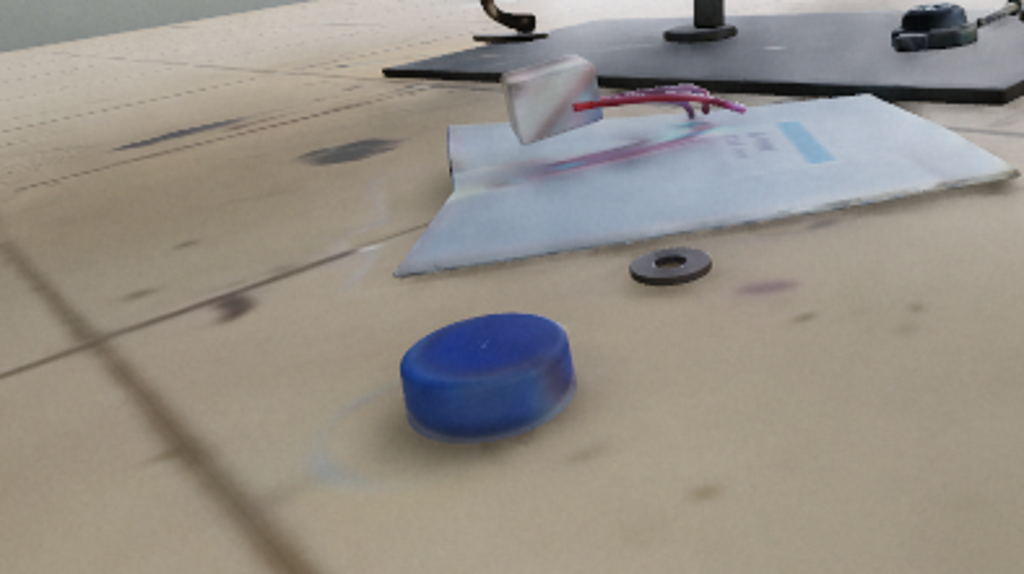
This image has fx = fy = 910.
Q: Check whether the blue bottle cap at [458, 388] measures more than 60 millimeters from side to side.
A: No.
Q: Need depth of the steel washer at [669, 276] from the camera. Report lengths in mm. Answer in a sentence.
A: It's about 250 millimeters away.
Q: Out of the black cap at [929, 22] and the parts bag at [544, 154], which one is the farther away? Answer in a sentence.
A: The black cap is the farther one.
